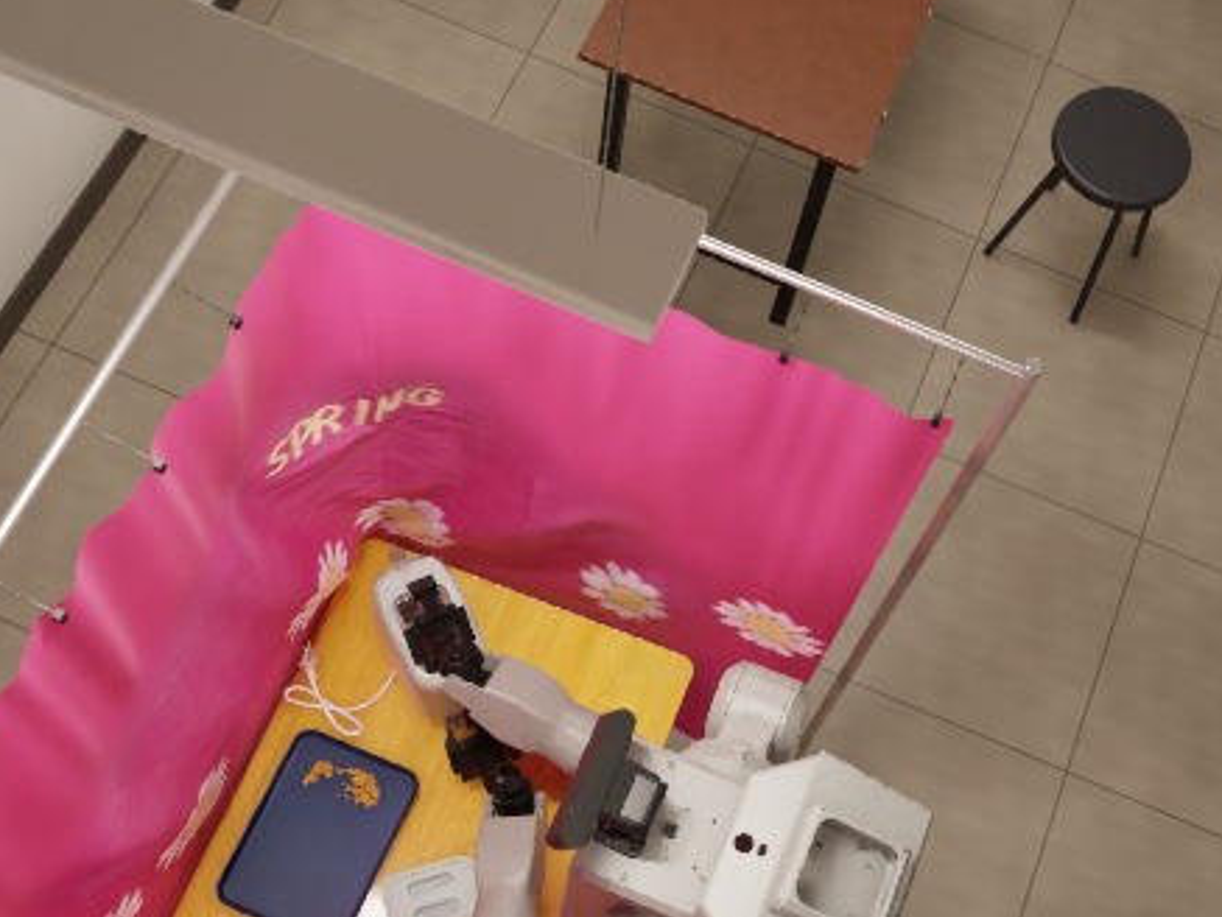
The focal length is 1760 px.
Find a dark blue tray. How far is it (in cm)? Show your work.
Position in the image: (320, 842)
Edges: (257, 808), (379, 867)
Apparent size = sqrt((379 - 257)^2 + (867 - 808)^2) = 136 px
Real size ≈ 21.6 cm
Depth = focal length * real size / apparent size = 1760 * 21.6 / 136 = 279.5 cm
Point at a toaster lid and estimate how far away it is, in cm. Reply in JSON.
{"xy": [415, 896], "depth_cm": 275.5}
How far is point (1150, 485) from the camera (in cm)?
410.3
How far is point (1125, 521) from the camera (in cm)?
405.6
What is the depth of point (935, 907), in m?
3.632
